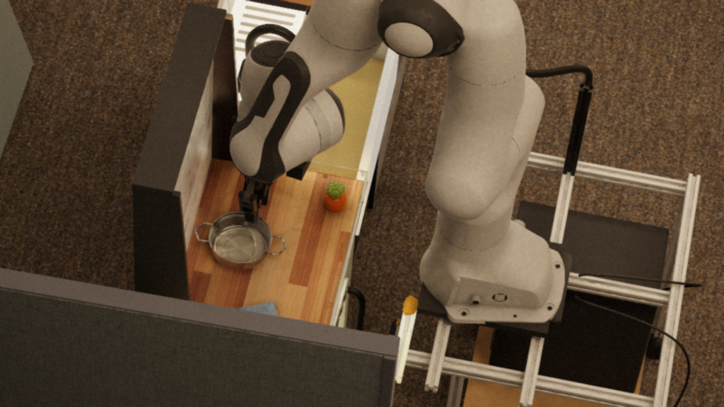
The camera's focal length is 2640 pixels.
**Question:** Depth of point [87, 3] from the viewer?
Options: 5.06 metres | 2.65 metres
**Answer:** 5.06 metres

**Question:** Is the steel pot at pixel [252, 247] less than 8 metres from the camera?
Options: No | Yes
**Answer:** Yes

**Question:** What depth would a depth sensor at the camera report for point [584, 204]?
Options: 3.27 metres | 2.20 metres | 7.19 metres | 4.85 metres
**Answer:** 4.85 metres

